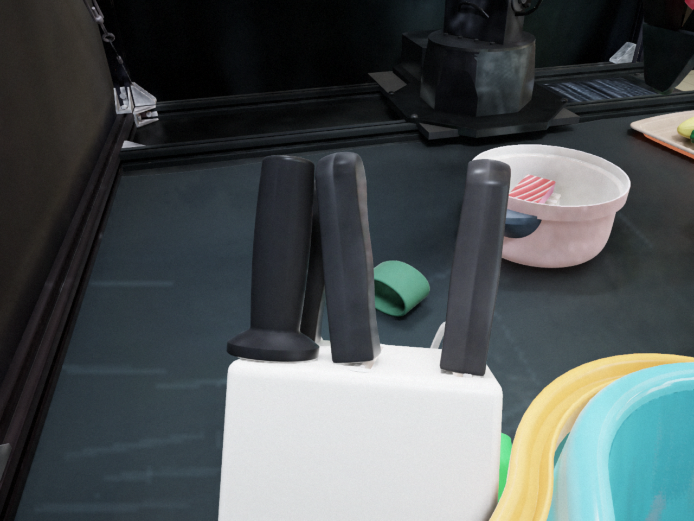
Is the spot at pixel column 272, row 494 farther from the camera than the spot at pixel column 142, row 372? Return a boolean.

False

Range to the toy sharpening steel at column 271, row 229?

141 mm.

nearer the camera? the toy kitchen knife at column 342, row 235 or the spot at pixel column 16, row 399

The toy kitchen knife at column 342, row 235.

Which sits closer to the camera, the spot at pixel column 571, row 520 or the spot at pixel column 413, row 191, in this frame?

The spot at pixel column 571, row 520.

